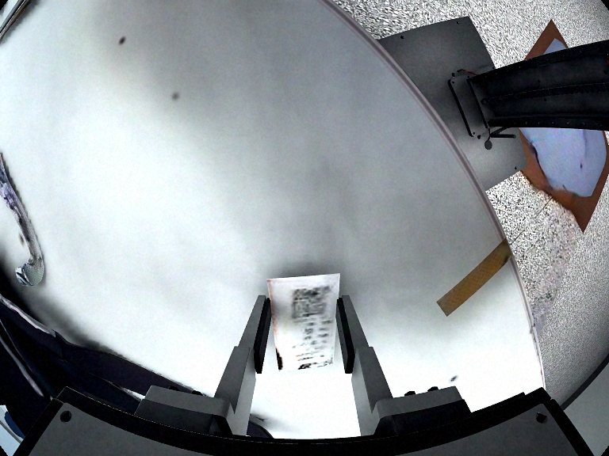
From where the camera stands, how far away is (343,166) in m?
0.13

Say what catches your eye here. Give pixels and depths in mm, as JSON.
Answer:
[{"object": "white paper tag", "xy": [301, 309], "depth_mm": 136}, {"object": "patterned fabric strip", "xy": [32, 265], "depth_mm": 150}]

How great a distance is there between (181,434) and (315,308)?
0.325ft

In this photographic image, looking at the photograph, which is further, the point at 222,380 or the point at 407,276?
the point at 407,276

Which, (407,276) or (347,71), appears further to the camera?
(407,276)

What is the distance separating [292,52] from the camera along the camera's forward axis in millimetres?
114

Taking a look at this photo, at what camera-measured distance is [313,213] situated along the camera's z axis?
141mm

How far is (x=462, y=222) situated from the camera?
141 millimetres

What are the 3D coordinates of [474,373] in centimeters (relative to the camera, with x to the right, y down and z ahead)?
(16.8, 14.3, 18.7)

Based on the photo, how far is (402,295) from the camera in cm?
15.7

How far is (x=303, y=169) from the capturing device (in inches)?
5.25

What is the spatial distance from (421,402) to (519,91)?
2.135ft

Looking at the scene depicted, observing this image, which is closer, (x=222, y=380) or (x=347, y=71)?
(x=222, y=380)

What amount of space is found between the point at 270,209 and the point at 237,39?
0.10 m

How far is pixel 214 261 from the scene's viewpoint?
5.91 inches

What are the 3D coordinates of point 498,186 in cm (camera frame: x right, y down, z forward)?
(92.1, -19.8, 97.4)

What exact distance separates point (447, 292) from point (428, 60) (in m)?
0.65

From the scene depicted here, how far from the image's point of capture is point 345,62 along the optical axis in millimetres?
116
